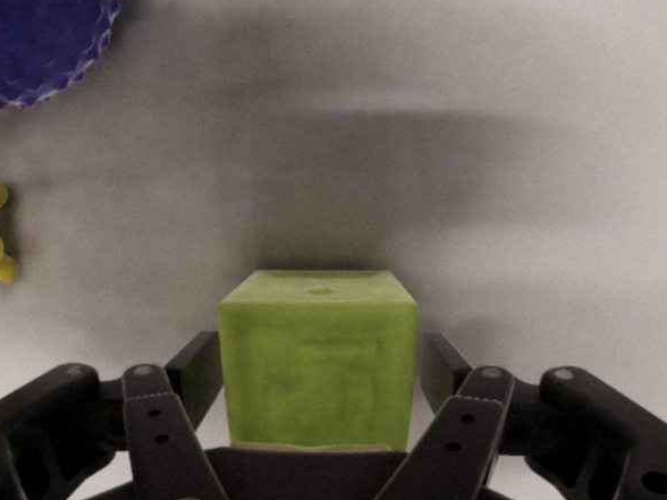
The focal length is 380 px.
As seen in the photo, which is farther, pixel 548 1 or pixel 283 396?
pixel 548 1

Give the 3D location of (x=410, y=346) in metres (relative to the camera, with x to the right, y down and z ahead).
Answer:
(0.021, 0.026, 0.099)

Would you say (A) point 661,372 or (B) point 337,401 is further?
(A) point 661,372

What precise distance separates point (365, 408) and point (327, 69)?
0.412 ft

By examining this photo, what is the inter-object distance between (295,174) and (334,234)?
1.11 inches

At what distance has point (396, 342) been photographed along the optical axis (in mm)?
99

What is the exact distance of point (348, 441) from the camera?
104mm

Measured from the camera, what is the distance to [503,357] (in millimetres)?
156

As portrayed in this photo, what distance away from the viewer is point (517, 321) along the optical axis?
6.08 inches

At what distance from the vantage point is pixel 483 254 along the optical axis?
0.151 m

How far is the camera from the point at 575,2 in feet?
0.445

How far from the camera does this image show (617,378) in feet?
0.523

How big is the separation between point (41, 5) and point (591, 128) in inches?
8.96

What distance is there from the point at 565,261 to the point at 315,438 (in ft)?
0.431

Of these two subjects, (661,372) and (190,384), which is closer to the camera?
(190,384)

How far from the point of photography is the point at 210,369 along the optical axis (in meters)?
0.116

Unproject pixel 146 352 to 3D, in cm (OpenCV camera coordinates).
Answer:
(-8.6, 4.7, 15.5)
